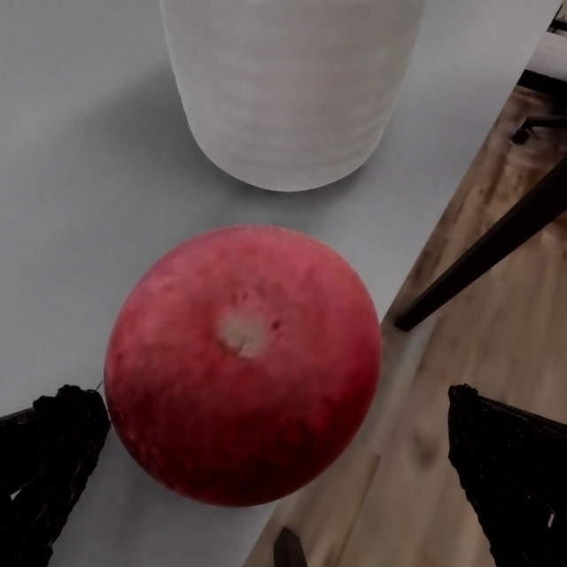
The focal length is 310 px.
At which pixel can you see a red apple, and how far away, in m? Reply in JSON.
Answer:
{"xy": [230, 361], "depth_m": 0.066}

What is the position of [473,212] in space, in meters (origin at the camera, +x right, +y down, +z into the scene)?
(0.710, -0.267, 1.141)

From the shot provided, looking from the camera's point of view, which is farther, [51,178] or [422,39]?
[422,39]

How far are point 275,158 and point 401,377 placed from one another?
2.808 feet

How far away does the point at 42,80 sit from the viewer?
0.20 metres

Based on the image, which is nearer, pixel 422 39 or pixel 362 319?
pixel 362 319

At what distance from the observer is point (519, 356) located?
890 mm

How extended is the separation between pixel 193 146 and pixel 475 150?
0.17 meters

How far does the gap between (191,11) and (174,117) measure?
10.6 centimetres

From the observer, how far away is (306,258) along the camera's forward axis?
0.248ft

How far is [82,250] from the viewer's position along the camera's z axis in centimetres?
14.3

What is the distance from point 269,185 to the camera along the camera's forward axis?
0.457 ft

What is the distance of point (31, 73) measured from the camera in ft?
0.66

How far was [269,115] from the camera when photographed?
107 mm

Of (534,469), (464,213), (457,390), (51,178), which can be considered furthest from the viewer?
(464,213)

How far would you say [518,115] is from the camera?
4.684 ft

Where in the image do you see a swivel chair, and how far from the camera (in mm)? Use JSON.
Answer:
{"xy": [527, 134], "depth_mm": 1272}

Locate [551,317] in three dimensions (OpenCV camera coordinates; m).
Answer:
(0.836, 0.106, 0.952)

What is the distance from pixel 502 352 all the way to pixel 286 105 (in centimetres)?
105.1
